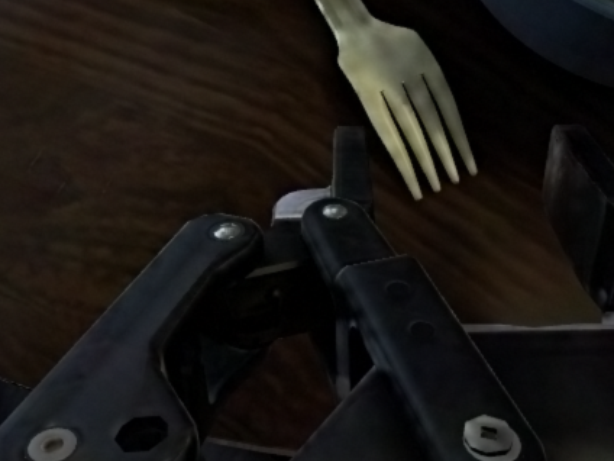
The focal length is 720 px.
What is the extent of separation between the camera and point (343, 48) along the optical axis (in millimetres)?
215

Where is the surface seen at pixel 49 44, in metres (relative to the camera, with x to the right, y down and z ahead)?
(-0.079, -0.058, 0.228)

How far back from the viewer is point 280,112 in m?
0.219

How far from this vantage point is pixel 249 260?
117 mm

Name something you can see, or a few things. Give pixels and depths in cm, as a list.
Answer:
- pale fork (372, 45): 21.1 cm

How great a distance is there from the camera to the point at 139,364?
0.094m

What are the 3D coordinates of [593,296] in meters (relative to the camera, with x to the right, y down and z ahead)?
(0.057, 0.013, 0.140)

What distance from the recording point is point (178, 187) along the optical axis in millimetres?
211

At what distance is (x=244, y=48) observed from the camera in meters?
0.227

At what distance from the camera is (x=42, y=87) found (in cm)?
22.3

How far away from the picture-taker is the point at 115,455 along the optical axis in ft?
0.268

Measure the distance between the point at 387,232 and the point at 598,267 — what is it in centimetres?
7.6

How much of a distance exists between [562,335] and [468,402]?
0.026 meters
